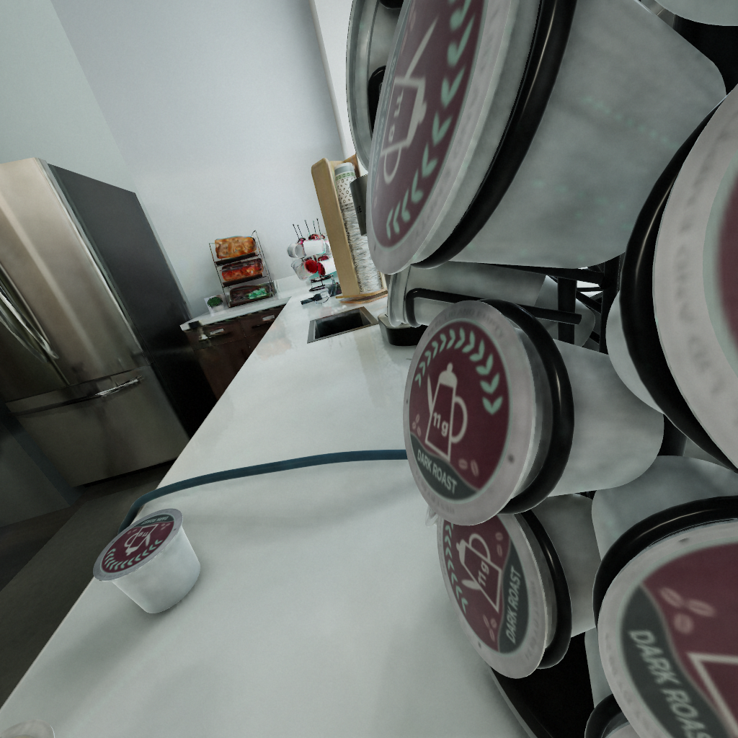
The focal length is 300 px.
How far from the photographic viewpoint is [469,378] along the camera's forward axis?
0.208 feet

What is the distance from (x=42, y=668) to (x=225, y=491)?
5.49 inches

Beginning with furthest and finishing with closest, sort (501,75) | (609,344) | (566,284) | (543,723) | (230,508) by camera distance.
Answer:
(230,508) > (543,723) > (566,284) > (609,344) > (501,75)

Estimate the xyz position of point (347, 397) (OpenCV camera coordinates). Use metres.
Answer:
(-0.030, 0.040, 0.420)

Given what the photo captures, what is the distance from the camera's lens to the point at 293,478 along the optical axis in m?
0.288

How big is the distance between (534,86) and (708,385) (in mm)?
34

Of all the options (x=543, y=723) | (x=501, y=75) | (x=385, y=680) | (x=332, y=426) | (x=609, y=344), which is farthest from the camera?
(x=332, y=426)

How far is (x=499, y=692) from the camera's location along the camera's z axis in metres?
0.128

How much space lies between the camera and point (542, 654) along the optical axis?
0.071m

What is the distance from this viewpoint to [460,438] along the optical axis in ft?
0.209

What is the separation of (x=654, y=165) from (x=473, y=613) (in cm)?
11.7

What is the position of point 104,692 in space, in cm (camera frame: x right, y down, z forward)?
(-14.2, 17.4, 16.2)

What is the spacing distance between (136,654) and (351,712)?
0.136 meters

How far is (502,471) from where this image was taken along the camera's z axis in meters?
0.053

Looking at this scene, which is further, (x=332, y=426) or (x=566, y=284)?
(x=332, y=426)

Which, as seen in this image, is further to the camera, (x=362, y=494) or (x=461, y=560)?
(x=362, y=494)

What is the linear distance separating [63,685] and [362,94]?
0.319 m

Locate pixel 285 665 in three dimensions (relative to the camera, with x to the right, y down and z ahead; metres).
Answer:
(-0.043, 0.152, 0.154)

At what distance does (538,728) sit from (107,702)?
8.21 inches

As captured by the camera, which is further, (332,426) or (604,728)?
(332,426)

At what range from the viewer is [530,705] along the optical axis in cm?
11.1

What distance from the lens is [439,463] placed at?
71mm

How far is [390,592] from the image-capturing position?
0.175m
